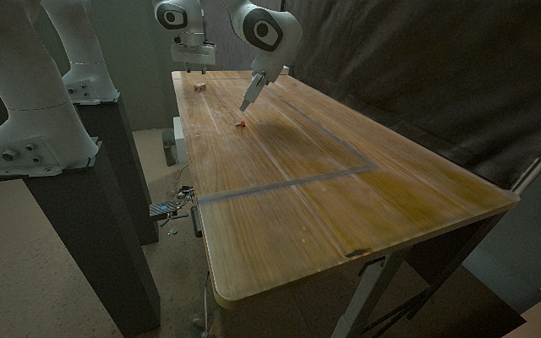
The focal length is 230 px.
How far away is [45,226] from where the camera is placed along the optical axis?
4.858 feet

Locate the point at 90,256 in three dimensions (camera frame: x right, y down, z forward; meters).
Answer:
(-0.551, 0.268, 0.720)

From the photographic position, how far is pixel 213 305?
115.2 centimetres

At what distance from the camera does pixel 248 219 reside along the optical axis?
18.25 inches

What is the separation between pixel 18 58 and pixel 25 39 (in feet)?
0.13

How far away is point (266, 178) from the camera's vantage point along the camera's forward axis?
581 millimetres

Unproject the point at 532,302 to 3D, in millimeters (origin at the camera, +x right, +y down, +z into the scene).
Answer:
(1425, 725, 1279)

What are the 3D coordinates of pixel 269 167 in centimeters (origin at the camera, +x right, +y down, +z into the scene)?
(-0.3, -0.3, 62.2)

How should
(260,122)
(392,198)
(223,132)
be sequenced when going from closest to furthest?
(392,198)
(223,132)
(260,122)

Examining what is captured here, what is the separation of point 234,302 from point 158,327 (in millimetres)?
1002

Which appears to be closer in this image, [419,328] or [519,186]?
[519,186]

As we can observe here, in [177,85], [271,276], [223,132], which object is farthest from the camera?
[177,85]

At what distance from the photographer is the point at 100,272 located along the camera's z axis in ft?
2.51

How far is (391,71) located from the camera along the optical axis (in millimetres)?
878

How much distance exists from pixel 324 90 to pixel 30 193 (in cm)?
218.4

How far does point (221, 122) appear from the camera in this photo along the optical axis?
84.6 cm

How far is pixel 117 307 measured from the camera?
2.906 ft

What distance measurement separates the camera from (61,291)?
3.818ft

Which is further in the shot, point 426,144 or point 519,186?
point 426,144

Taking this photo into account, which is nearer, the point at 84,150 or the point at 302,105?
the point at 84,150

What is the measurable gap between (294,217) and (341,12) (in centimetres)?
104.9

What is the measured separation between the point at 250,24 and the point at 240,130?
1.037ft

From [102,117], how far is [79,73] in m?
0.18
